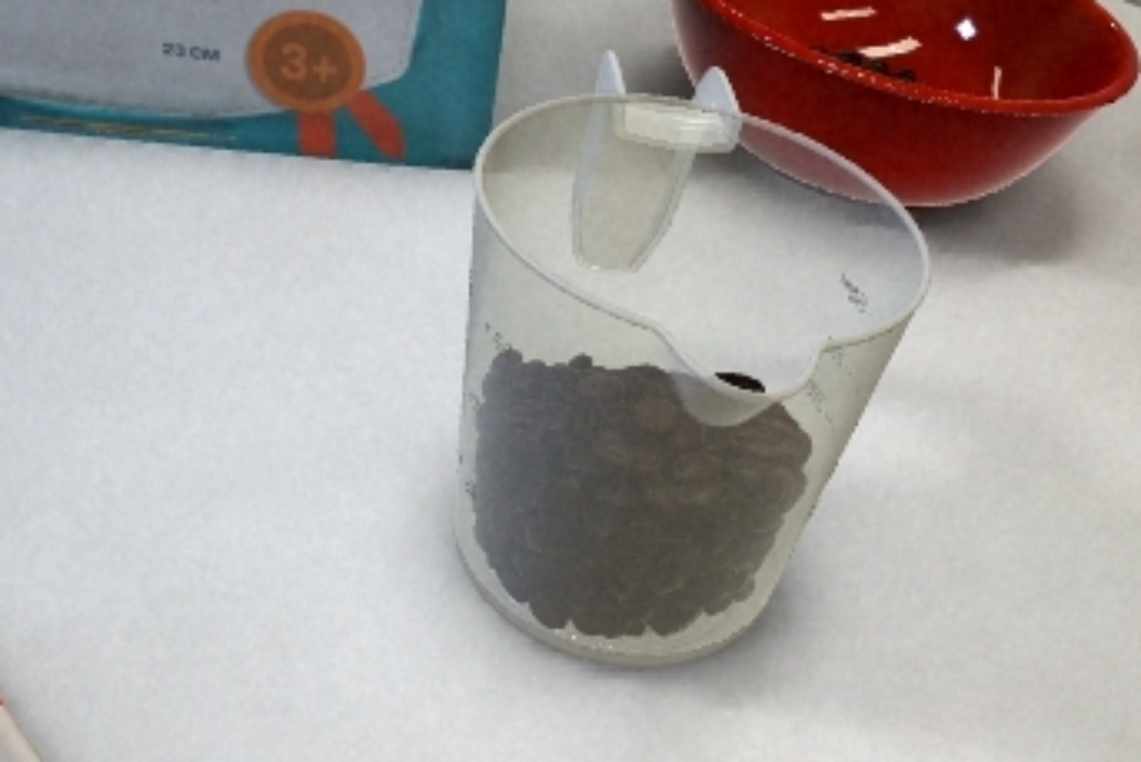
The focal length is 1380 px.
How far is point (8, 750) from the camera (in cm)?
22.6
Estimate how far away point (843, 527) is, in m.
0.33
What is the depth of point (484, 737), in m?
0.26
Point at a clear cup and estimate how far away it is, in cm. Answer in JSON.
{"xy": [617, 301], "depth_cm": 29.9}
